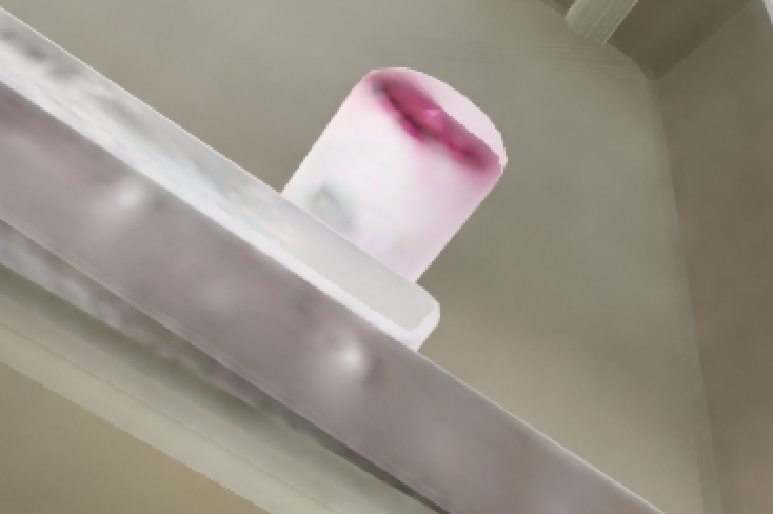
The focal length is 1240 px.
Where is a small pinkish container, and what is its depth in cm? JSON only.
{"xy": [392, 203], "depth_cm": 18.2}
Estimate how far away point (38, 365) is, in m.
0.132
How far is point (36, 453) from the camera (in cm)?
15.1
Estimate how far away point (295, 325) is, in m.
0.162
